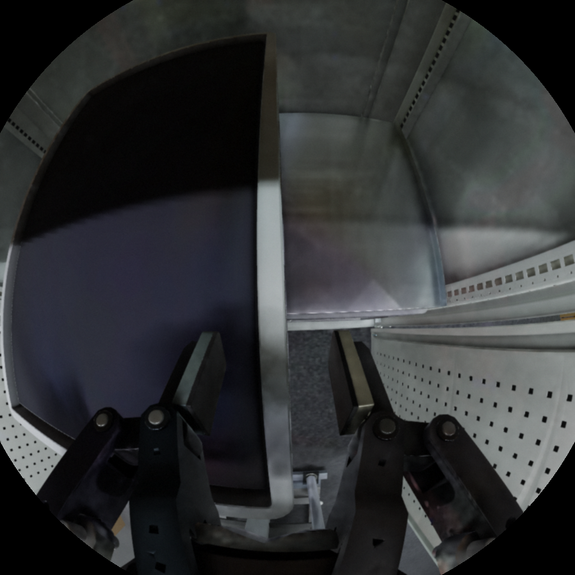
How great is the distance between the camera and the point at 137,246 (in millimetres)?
143

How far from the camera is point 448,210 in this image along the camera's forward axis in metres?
0.427

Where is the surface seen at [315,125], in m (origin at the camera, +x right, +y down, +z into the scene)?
(0.080, -0.463, 0.525)

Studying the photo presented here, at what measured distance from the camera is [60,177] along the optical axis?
0.536ft

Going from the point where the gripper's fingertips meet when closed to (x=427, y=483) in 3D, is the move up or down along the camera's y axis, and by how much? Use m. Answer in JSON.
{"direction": "down", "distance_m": 0.037}

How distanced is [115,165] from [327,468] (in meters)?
1.297

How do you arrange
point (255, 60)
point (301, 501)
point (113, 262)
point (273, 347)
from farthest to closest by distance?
point (301, 501), point (255, 60), point (113, 262), point (273, 347)

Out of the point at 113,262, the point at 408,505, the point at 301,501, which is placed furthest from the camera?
the point at 301,501

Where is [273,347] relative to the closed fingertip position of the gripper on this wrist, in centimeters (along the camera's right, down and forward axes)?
(-0.3, 0.8, 2.4)

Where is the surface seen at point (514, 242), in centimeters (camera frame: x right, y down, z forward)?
(39.3, -7.8, 24.2)

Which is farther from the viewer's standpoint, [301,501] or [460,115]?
[301,501]

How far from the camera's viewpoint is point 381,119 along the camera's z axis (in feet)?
1.784

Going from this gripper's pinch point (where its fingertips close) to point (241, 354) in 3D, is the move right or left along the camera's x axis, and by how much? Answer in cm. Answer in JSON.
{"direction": "left", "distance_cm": 2.3}

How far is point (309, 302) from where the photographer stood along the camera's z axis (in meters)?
0.446

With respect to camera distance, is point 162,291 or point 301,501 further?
point 301,501

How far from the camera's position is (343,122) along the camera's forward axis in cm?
52.9

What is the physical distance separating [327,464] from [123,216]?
1227 mm

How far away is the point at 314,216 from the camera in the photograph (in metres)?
0.475

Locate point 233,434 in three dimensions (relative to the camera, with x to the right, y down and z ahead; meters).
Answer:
(-0.035, 0.095, 0.121)

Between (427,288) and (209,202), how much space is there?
48.6cm

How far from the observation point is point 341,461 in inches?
34.03

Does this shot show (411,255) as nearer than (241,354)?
No

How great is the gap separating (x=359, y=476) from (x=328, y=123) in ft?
2.366

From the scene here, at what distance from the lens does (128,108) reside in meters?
0.178

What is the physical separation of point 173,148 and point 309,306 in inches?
14.22

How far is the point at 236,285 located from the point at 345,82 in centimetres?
66.7

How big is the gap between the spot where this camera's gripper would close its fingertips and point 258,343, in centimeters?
5.3
